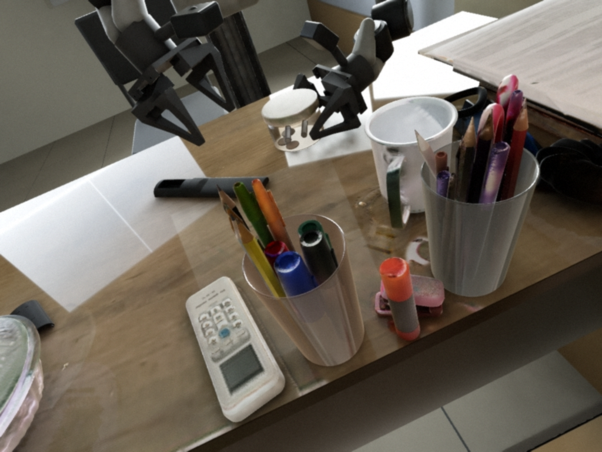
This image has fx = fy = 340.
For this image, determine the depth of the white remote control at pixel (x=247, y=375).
Roughly 28.1 centimeters.
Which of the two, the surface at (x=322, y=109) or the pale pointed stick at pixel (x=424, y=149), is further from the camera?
The surface at (x=322, y=109) is further.
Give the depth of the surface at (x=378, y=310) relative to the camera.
30.3 centimeters.
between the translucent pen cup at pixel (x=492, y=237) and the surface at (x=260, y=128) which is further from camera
The surface at (x=260, y=128).
